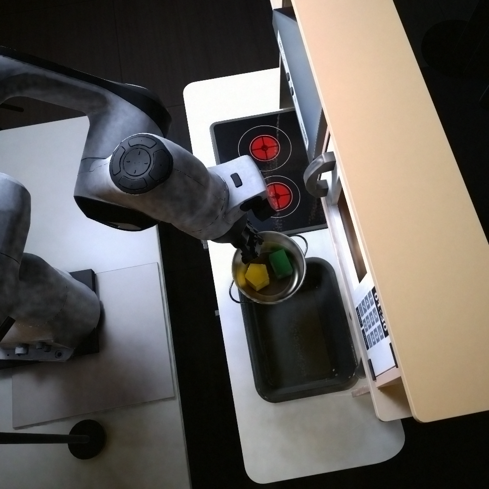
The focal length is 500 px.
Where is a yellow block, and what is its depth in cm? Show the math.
Location: (260, 279)
Edge pixels: (244, 279), (267, 273)
Size in pixels = sqrt((267 - 244)^2 + (279 - 273)^2) = 24 px
Physical size ≈ 4.2 cm
Distance from the camera = focal length * physical size / size in pixels = 500 * 4.2 / 24 = 87.5 cm
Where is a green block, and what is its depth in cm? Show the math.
Location: (281, 262)
Edge pixels: (275, 252), (286, 276)
Size in pixels = sqrt((286 - 275)^2 + (276 - 252)^2) = 26 px
Physical size ≈ 4.7 cm
Distance from the camera = focal length * physical size / size in pixels = 500 * 4.7 / 26 = 90.4 cm
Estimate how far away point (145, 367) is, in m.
0.98
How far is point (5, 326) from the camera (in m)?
0.54
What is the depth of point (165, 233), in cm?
156.5
